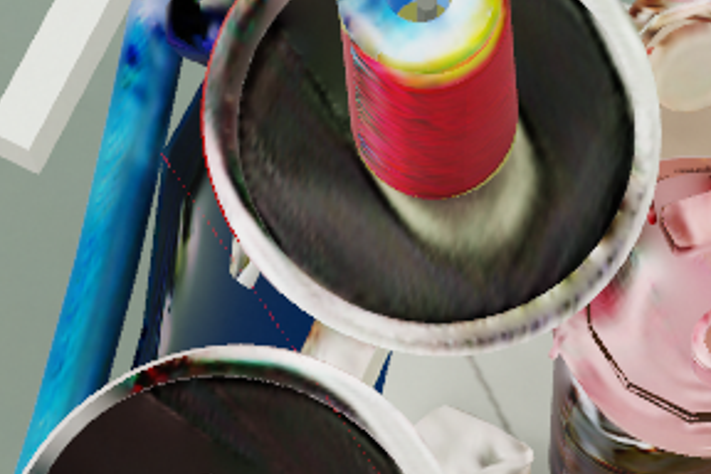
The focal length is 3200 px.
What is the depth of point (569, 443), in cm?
103.2
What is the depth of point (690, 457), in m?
1.01
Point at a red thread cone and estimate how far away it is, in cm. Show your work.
Position in the image: (430, 144)
Opposite edges: (346, 67), (512, 48)
Apparent size = sqrt((512 - 346)^2 + (67 - 48)^2) = 167 px
Physical size: about 4.2 cm
Distance from the camera = focal length * physical size / apparent size = 3200 * 4.2 / 167 = 80.5 cm
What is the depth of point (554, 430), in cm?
105.8
